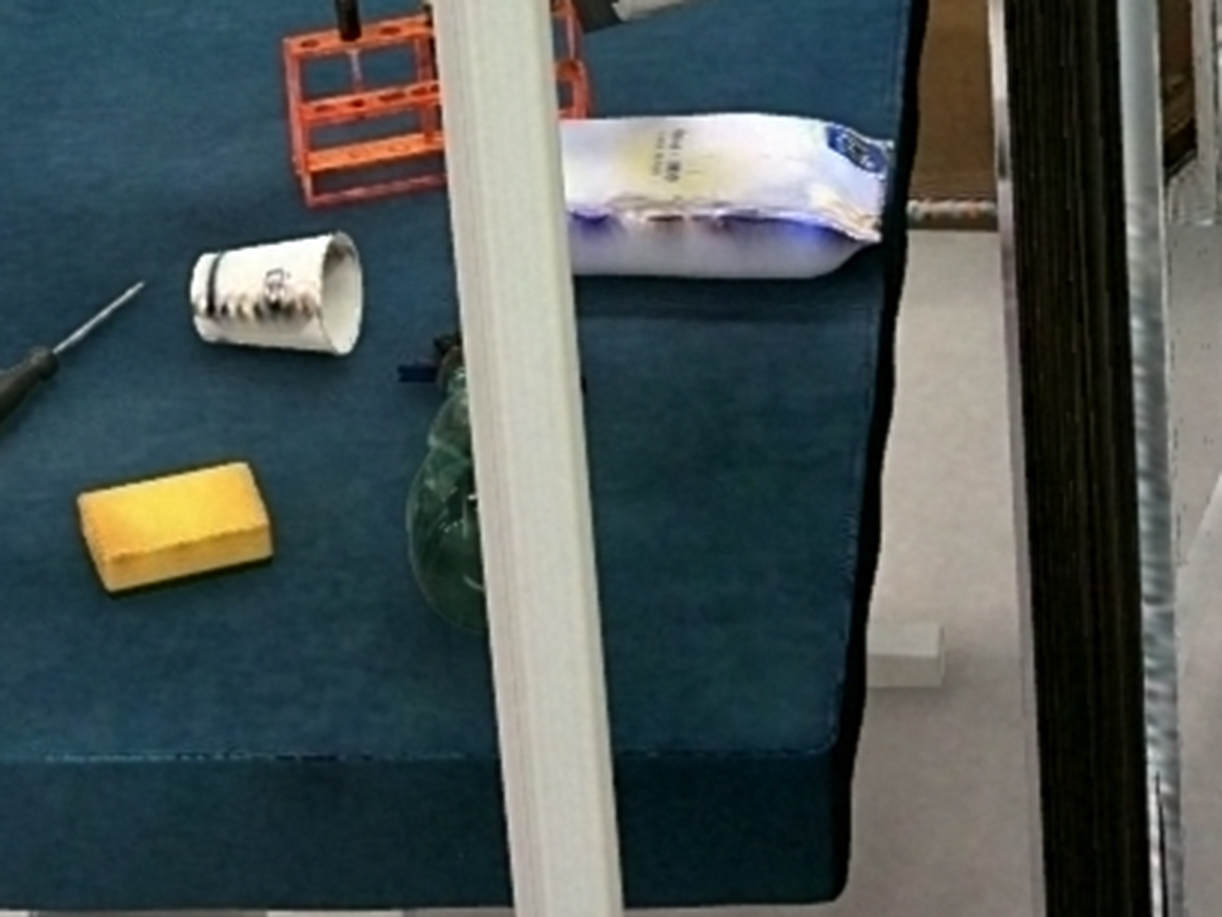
Operator: Depth estimate for the white bag, please. Use meters. A rough figure will do. Format: JSON
Robot: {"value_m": 4.3}
Operator: Distance of the orange rack located at column 437, row 138 relative to the white bag located at column 754, row 222 (meters)? A rough figure will do. Format: JSON
Robot: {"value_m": 0.3}
Operator: Next: overall length of the white paper cup. Use meters. A rough figure will do. Format: JSON
Robot: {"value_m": 0.1}
Operator: How long is the yellow sponge (meters)? A rough figure will do. Format: JSON
Robot: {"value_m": 0.1}
